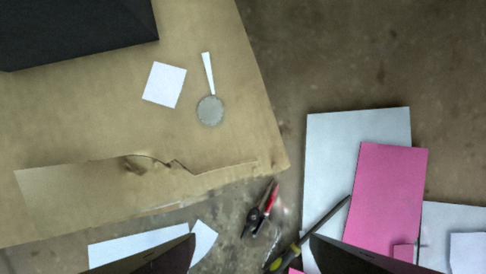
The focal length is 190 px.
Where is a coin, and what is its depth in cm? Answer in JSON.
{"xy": [207, 109], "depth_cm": 17.0}
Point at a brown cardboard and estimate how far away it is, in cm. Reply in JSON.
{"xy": [125, 149], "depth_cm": 17.6}
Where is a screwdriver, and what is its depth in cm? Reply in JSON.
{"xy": [292, 249], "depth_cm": 20.1}
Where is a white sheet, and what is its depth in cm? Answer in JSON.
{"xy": [380, 125], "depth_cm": 19.9}
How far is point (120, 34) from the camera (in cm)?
14.7
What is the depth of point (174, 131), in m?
0.17
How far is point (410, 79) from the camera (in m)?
0.20
